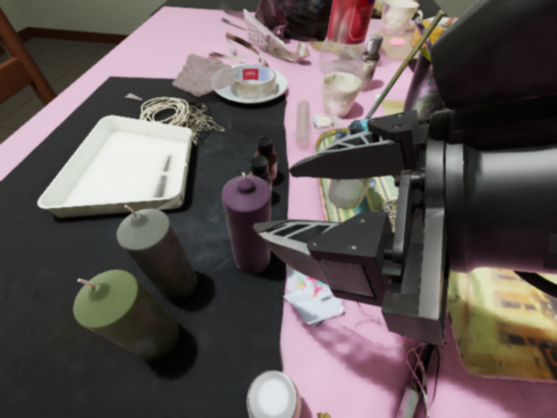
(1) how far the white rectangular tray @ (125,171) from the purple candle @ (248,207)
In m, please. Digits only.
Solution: 0.258
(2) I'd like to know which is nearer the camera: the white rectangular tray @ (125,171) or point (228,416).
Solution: point (228,416)
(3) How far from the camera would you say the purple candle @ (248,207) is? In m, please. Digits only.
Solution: 0.202
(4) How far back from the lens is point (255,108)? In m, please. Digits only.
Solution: 0.485
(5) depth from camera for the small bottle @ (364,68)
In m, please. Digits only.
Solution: 0.506
